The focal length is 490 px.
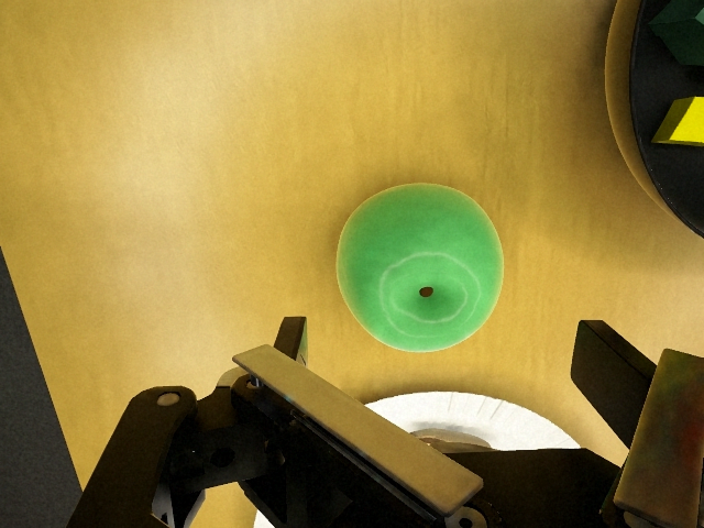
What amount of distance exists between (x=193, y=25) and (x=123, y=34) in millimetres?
34

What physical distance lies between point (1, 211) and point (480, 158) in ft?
0.838

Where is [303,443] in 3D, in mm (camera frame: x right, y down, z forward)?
(-9, 32, 88)

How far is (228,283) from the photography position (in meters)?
0.275

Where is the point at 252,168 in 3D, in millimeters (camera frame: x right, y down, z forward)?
(-52, -50, 255)

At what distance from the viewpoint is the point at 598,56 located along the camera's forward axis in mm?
239

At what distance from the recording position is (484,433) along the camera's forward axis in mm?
299

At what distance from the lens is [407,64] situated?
9.45 inches

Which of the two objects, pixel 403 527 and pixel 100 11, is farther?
pixel 100 11

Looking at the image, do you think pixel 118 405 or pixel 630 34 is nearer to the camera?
pixel 630 34

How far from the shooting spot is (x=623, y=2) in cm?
18.9

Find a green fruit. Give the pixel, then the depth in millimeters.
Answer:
(428, 253), 195 millimeters

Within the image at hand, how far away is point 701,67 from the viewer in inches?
9.30

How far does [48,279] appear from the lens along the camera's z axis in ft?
0.900

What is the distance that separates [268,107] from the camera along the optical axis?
24.6 centimetres

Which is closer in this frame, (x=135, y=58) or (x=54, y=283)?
(x=135, y=58)

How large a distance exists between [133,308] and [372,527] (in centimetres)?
24.0

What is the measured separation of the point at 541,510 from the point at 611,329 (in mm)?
83
